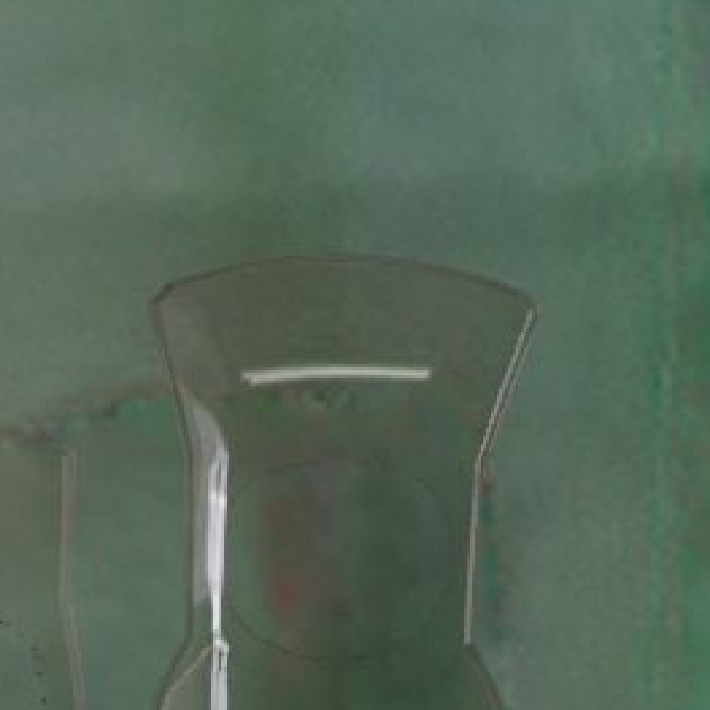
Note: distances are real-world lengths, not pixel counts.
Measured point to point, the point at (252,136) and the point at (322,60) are 1.0 centimetres apart.
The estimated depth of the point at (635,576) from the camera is 19.0 centimetres.
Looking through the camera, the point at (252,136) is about 17.7 centimetres away.
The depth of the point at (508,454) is 18.6 centimetres.
